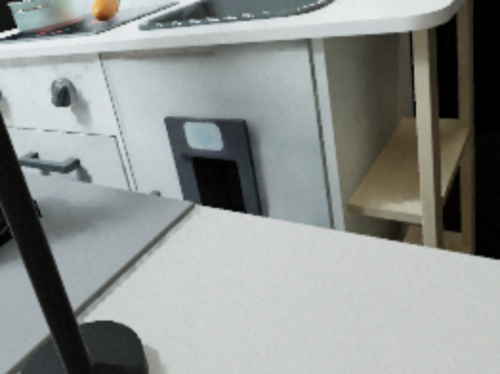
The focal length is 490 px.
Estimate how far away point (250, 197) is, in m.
0.531
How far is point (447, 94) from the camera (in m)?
1.369
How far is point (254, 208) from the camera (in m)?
0.535
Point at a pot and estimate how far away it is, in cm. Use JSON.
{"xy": [56, 10], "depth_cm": 74.8}
